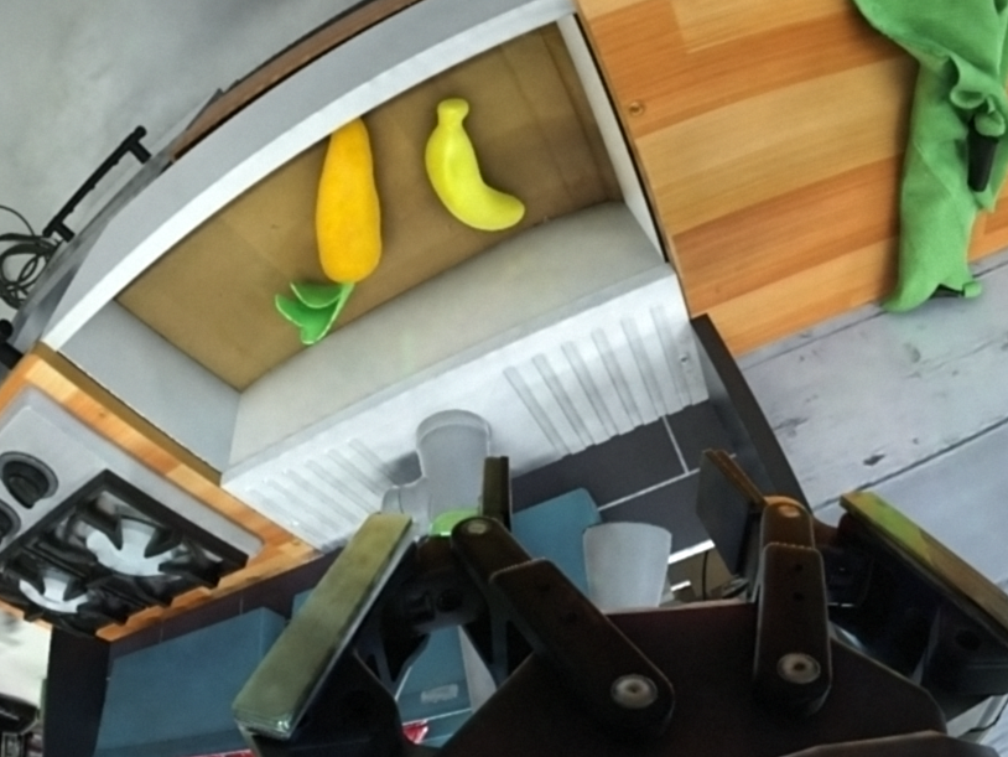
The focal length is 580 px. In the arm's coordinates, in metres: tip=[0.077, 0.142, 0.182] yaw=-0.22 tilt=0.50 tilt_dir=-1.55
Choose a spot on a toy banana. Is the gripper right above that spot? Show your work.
Toy banana: at (469, 196)
Where the gripper would land: (492, 154)
Offset right in the picture ≈ -0.018 m
Offset up in the picture ≈ -0.010 m
Picture right, in the arm's axes = (cos(yaw), sin(yaw)) = (cos(-0.22), sin(-0.22)) = (0.976, -0.218)
Picture up, in the arm's axes = (-sin(yaw), cos(yaw)) = (0.218, 0.976)
Move = offset right × picture right + offset up × picture up = -0.018 × (0.976, -0.218) + (-0.010) × (0.218, 0.976) = (-0.020, -0.006) m
New position = tip + move = (0.077, 0.142) + (-0.020, -0.006) = (0.057, 0.136) m
Distance to move = √((-0.020)² + (-0.006)²) = 0.021 m
Lined up (within 0.02 m)? 0.021 ≥ 0.02, so no
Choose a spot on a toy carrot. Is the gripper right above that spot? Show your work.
Toy carrot: at (347, 224)
Where the gripper would land: (492, 154)
Offset right in the picture ≈ -0.087 m
Offset up in the picture ≈ -0.013 m
Picture right, in the arm's axes = (cos(yaw), sin(yaw)) = (cos(-0.22), sin(-0.22)) = (0.976, -0.218)
Picture up, in the arm's axes = (-sin(yaw), cos(yaw)) = (0.218, 0.976)
Move = offset right × picture right + offset up × picture up = -0.087 × (0.976, -0.218) + (-0.013) × (0.218, 0.976) = (-0.088, 0.006) m
New position = tip + move = (0.077, 0.142) + (-0.088, 0.006) = (-0.011, 0.148) m
Distance to move = √((-0.088)² + 0.006²) = 0.088 m
Lined up (within 0.02 m)? 0.088 ≥ 0.02, so no
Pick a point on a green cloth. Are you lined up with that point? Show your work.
Green cloth: at (957, 19)
Where the gripper would land: (492, 154)
Offset right in the picture ≈ 0.197 m
Offset up in the picture ≈ 0.137 m
Picture right, in the arm's axes = (cos(yaw), sin(yaw)) = (cos(-0.22), sin(-0.22)) = (0.976, -0.218)
Picture up, in the arm's axes = (-sin(yaw), cos(yaw)) = (0.218, 0.976)
Move = offset right × picture right + offset up × picture up = 0.197 × (0.976, -0.218) + 0.137 × (0.218, 0.976) = (0.222, 0.091) m
New position = tip + move = (0.077, 0.142) + (0.222, 0.091) = (0.299, 0.233) m
Distance to move = √(0.222² + 0.091²) = 0.240 m
Lined up (within 0.02 m)? 0.240 ≥ 0.02, so no
